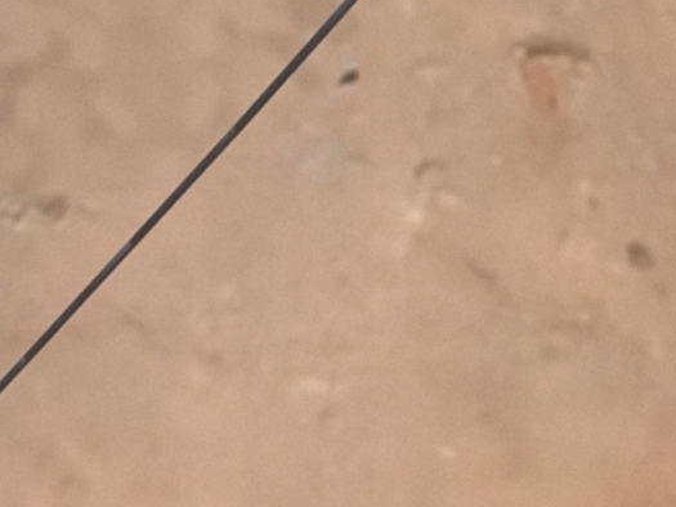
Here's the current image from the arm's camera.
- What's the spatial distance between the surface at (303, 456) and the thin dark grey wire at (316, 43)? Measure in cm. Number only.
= 14.8
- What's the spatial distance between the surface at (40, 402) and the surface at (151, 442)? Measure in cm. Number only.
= 3.2
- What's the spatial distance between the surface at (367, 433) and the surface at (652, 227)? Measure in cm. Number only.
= 11.1
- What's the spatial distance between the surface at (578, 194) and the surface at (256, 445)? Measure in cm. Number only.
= 12.7
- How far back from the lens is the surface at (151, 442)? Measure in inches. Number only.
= 15.8
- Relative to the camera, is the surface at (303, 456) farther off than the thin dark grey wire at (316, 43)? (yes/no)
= yes
